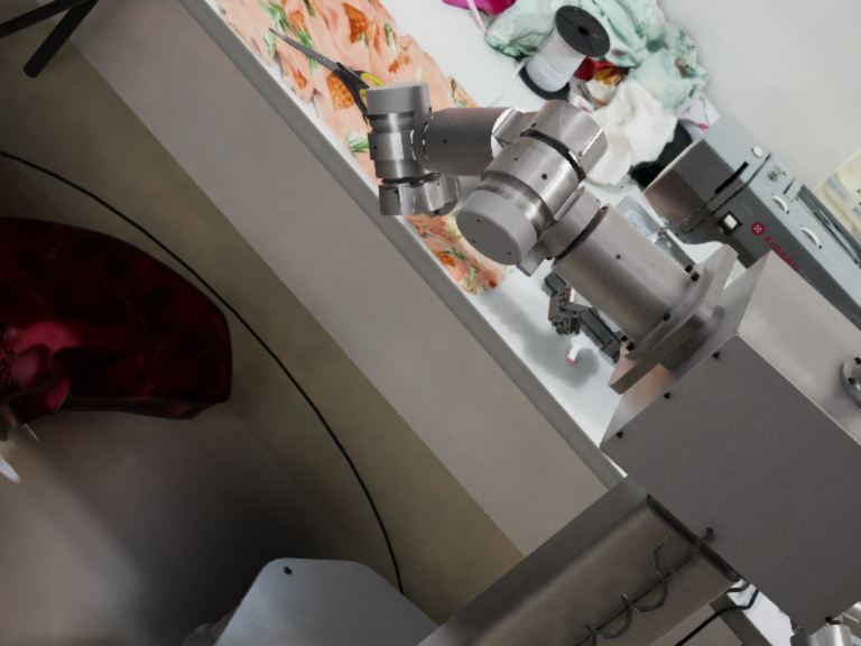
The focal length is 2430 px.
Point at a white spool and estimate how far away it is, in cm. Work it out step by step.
Position in the image: (584, 34)
Endpoints: (530, 89), (595, 17)
Span in the image = √((595 − 530)² + (89 − 17)²) = 97 px
Physical span ≈ 13.9 cm
Distance = focal length × physical span / span in the image = 2430 × 13.9 / 97 = 348.2 cm
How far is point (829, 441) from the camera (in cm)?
249.0
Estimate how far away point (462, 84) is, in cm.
339.1
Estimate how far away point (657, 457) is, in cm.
257.0
